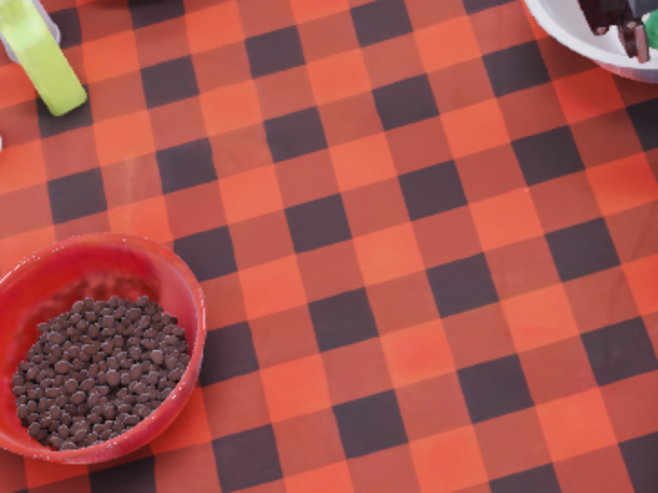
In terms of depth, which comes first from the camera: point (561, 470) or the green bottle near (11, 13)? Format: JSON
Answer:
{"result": "point (561, 470)"}
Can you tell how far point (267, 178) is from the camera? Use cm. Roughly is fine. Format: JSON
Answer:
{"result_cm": 122}
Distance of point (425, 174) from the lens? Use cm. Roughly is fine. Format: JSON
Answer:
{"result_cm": 119}
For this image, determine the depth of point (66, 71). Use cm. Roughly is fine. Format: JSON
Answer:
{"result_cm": 126}
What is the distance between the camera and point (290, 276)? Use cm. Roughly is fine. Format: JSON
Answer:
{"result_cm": 117}
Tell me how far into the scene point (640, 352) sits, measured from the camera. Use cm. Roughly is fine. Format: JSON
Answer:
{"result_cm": 108}
